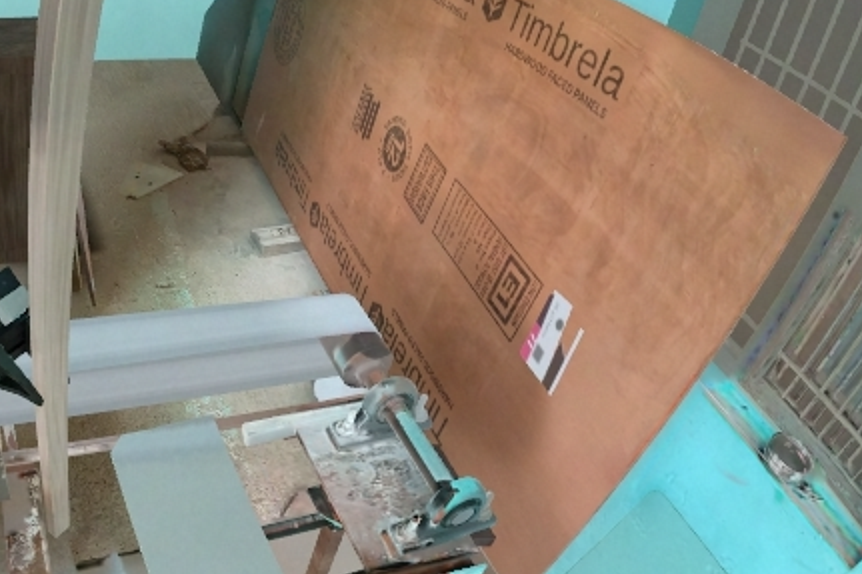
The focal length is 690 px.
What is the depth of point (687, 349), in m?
1.16
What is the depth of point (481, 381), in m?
1.73
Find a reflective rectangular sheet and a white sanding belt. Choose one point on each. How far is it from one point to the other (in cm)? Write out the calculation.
Reflective rectangular sheet: at (199, 541), depth: about 89.9 cm
White sanding belt: at (117, 351), depth: about 94.6 cm
Offset across the image: about 29.1 cm
Depth offset = 94.6 - 89.9 = 4.7 cm
Total distance = sqrt(offset across the image^2 + depth offset^2) = sqrt(29.1^2 + 4.7^2) = 29.5 cm
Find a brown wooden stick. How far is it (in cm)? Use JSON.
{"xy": [55, 149], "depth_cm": 41.3}
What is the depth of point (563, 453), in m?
1.46
